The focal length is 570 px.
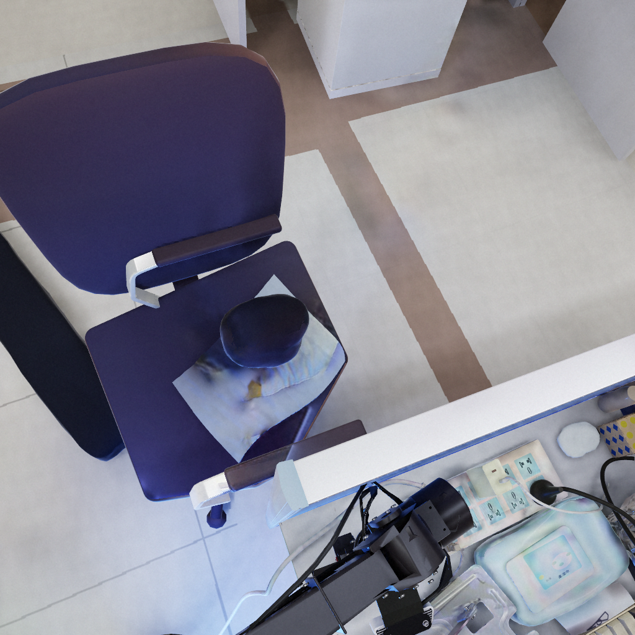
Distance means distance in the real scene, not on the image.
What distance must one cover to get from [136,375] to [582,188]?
1.687 metres

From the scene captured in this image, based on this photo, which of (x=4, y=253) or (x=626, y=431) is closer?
(x=626, y=431)

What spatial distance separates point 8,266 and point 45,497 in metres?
0.647

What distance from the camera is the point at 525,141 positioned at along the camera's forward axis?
6.878ft

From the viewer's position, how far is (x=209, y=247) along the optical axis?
1099mm

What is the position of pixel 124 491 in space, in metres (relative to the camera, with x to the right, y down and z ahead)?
(-0.523, 0.471, 1.537)

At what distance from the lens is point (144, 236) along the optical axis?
1.035m

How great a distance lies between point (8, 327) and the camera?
60.72 inches

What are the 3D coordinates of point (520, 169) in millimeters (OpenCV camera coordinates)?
(732, -533, 2047)

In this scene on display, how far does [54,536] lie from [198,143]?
1158 mm

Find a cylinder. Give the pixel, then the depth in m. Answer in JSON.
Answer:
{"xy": [616, 403], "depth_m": 0.904}

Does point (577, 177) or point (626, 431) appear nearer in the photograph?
point (626, 431)

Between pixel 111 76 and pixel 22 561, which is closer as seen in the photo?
pixel 111 76

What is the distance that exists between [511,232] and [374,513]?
1369 millimetres

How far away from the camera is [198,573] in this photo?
1.482 meters

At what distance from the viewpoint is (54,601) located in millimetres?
1430

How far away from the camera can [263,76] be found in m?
0.794

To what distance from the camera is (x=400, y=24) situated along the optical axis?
185.9 cm
